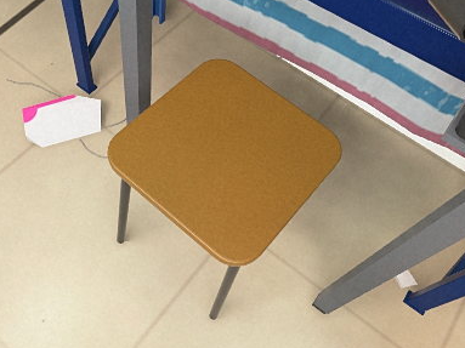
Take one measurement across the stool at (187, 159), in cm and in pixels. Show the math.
Physical size: about 33.5 cm
Edges: (135, 118), (280, 231)
Apparent size = sqrt((280 - 135)^2 + (231 - 118)^2) = 184 px
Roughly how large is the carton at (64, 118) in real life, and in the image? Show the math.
Physical size: about 22.7 cm
Edges: (25, 129), (101, 108)
Apparent size = sqrt((101 - 25)^2 + (129 - 108)^2) = 79 px
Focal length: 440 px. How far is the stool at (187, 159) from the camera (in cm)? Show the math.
Distance from the camera = focal length * physical size / apparent size = 440 * 33.5 / 184 = 80.1 cm
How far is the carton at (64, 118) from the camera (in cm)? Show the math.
Distance from the camera = focal length * physical size / apparent size = 440 * 22.7 / 79 = 126.4 cm
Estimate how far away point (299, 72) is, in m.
1.51
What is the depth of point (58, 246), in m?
1.16
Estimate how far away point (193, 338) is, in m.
1.08
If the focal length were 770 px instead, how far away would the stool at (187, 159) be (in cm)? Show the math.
Distance from the camera = focal length * physical size / apparent size = 770 * 33.5 / 184 = 140.2 cm
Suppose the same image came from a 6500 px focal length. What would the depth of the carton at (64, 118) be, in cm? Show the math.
Distance from the camera = focal length * physical size / apparent size = 6500 * 22.7 / 79 = 1867.7 cm
